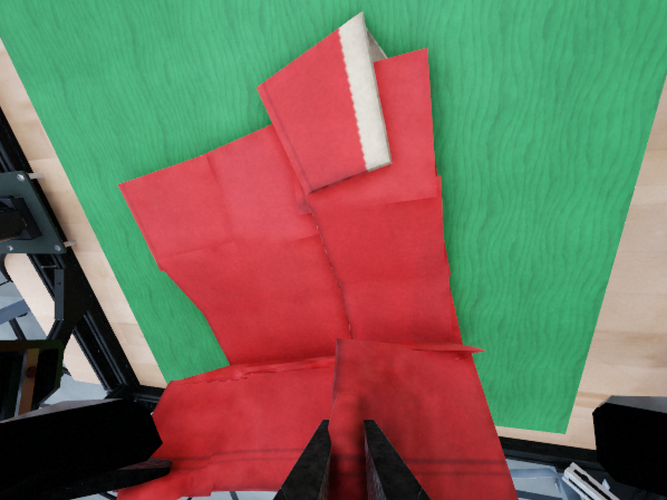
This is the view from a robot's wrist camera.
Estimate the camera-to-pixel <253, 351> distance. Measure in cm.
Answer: About 27.9 cm
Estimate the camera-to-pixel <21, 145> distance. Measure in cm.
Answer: About 39.2 cm
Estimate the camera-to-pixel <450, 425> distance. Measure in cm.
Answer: About 12.7 cm
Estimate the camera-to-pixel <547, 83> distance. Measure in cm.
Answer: About 14.7 cm
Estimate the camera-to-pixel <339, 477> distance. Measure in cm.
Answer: About 8.3 cm
